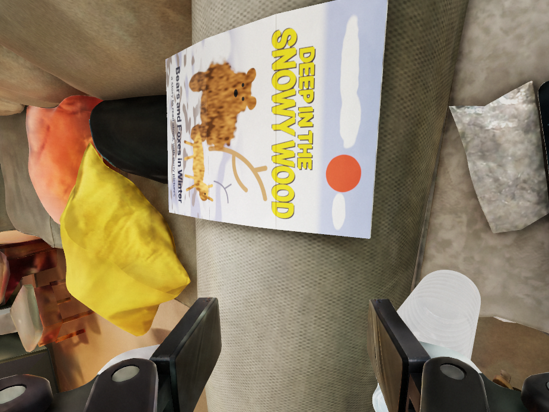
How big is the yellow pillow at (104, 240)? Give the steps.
True size ≈ 33.5 cm
Edges: (66, 205), (168, 300)
Apparent size = √((168 - 66)² + (300 - 205)²) = 139 px
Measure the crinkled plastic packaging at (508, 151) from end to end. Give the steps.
True size ≈ 11.2 cm
Edges: (493, 101), (531, 223)
Apparent size = √((531 - 493)² + (223 - 101)²) = 128 px
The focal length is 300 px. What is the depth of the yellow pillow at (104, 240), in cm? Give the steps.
Depth = focal length · true size / apparent size = 300 · 33.5 / 139 = 72.3 cm
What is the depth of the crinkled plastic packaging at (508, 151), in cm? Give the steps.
Depth = focal length · true size / apparent size = 300 · 11.2 / 128 = 26.2 cm
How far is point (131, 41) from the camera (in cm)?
40.2
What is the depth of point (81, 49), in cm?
43.9
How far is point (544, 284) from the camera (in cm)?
28.2
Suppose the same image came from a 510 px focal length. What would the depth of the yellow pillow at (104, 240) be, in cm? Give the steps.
Depth = focal length · true size / apparent size = 510 · 33.5 / 139 = 122.9 cm
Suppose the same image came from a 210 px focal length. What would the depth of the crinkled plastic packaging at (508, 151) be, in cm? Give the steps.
Depth = focal length · true size / apparent size = 210 · 11.2 / 128 = 18.4 cm
